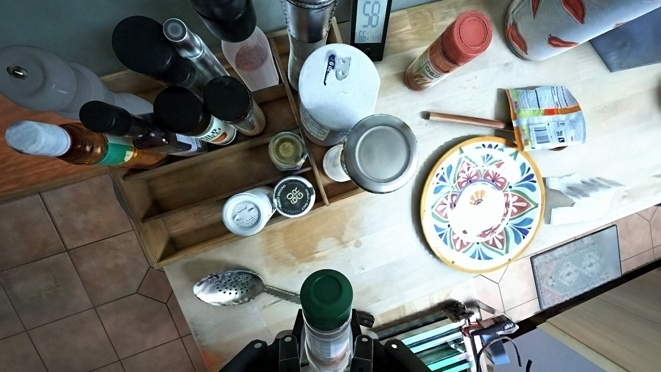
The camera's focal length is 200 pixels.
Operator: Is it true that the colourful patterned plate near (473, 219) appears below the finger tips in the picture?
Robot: No.
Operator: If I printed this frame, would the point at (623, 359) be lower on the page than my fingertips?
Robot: Yes.
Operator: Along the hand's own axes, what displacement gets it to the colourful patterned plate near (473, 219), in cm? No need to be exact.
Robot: 29 cm to the right, 7 cm up, 21 cm forward.
